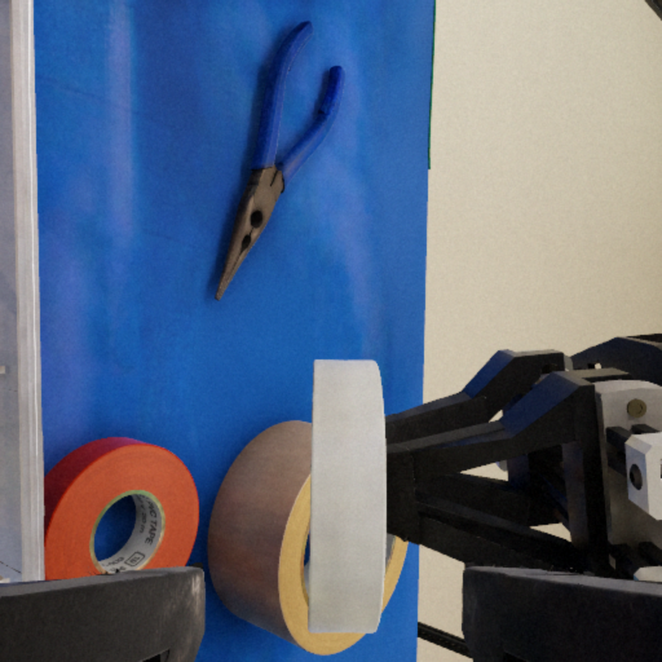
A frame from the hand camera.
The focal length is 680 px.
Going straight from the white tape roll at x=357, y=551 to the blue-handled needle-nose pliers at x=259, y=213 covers 22.2 centimeters.
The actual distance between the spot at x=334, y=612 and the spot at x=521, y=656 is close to 7.3 centimeters.
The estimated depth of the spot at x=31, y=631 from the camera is 6.7 centimeters.
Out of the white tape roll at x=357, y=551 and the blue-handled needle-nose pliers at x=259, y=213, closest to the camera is the white tape roll.
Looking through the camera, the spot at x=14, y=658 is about 6.3 centimeters away.
